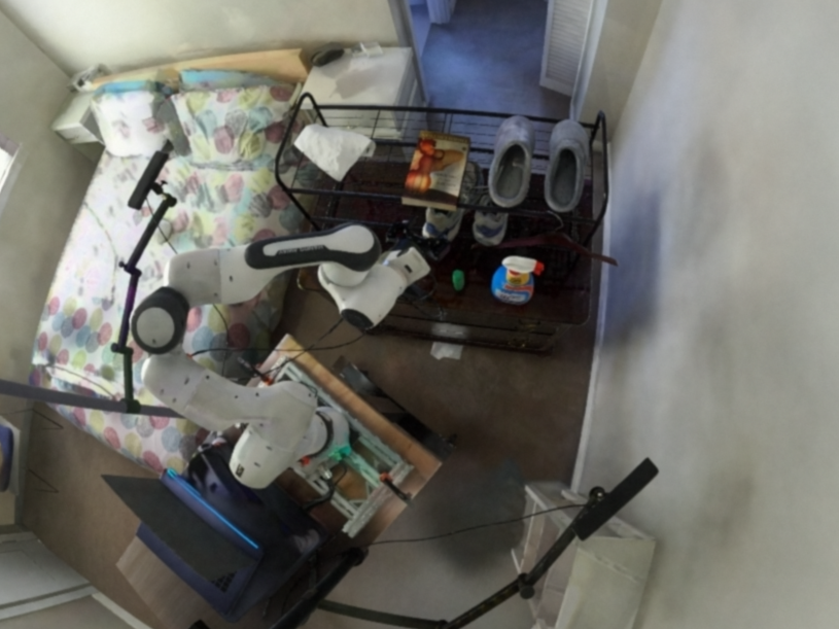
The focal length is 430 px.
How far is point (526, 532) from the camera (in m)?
1.67
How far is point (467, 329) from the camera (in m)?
1.61
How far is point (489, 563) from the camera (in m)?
1.65
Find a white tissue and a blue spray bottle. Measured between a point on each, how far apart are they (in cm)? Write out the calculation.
White tissue: pixel (344, 152), depth ≈ 108.2 cm
Blue spray bottle: pixel (505, 285), depth ≈ 109.6 cm
Gap in the image plane ≈ 54.7 cm
Depth gap = 109.6 - 108.2 = 1.4 cm
Total distance = √(gap in the image plane² + depth gap²) = √(54.7² + 1.4²) = 54.7 cm
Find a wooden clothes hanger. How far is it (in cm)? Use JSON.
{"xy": [556, 237], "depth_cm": 100.9}
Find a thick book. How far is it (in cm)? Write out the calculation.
Position in the image: (425, 173)
Opposite edges: (410, 165), (464, 176)
Size in pixels = √((464 - 410)² + (176 - 165)²) = 55 px
Real size ≈ 13.3 cm
Distance = focal length · real size / size in pixels = 430 · 13.3 / 55 = 104.0 cm
